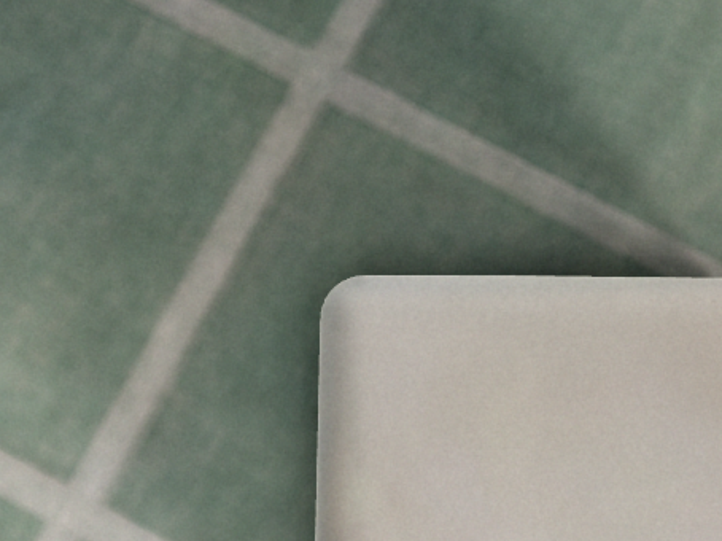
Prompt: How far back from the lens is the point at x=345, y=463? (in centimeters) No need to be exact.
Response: 11 centimeters.

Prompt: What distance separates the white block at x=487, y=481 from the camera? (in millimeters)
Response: 110 millimeters.

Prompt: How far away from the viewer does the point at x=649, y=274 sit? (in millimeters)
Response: 139 millimeters.

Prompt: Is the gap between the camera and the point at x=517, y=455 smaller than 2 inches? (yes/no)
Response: No.

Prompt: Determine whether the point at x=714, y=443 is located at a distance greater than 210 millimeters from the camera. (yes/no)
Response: No.

